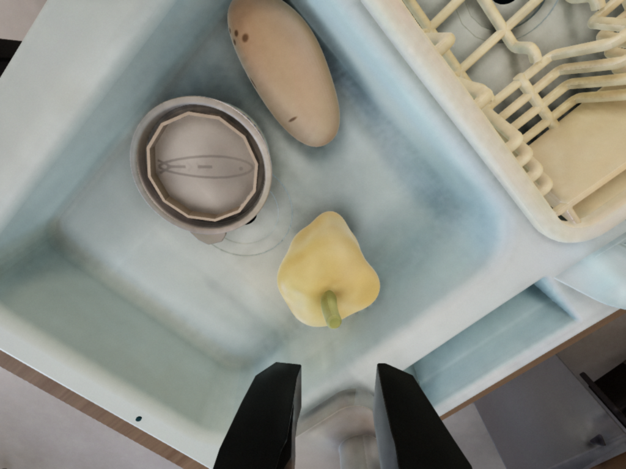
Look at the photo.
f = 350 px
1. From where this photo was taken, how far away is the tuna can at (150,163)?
Maybe 16.4 cm.
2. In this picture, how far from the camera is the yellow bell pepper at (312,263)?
It's about 15.7 cm away.
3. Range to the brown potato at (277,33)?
Close to 14.1 cm.
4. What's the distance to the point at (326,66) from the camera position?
I'd say 15.4 cm.
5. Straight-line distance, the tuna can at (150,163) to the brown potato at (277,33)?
They're about 8.2 cm apart.
